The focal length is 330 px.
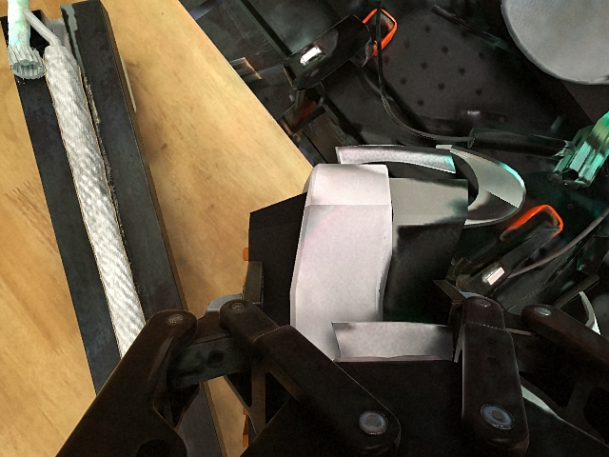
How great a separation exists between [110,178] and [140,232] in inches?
1.69

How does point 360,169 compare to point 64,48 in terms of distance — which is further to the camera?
point 64,48

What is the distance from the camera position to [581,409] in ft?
0.310

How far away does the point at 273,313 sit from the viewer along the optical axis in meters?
0.144

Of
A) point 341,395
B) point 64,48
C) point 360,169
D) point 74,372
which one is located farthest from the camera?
point 74,372

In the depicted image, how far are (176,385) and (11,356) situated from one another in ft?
0.883

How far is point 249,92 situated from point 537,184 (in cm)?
27.6

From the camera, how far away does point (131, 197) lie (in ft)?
0.759

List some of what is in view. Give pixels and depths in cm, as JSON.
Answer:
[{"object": "white strapped gear", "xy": [349, 228], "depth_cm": 13.1}, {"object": "white rope", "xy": [99, 199], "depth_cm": 21.6}]

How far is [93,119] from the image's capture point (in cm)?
23.2

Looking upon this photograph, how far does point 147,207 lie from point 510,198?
22.6 cm

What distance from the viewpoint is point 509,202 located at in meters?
0.176

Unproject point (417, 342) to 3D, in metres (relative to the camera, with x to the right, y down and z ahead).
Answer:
(0.041, 0.042, 0.122)

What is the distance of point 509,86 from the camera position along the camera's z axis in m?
0.305

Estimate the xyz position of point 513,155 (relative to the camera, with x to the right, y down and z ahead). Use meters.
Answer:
(0.190, -0.066, 0.302)

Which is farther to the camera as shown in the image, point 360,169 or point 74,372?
point 74,372

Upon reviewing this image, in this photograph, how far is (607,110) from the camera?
0.273 m

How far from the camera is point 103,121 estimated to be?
0.764ft
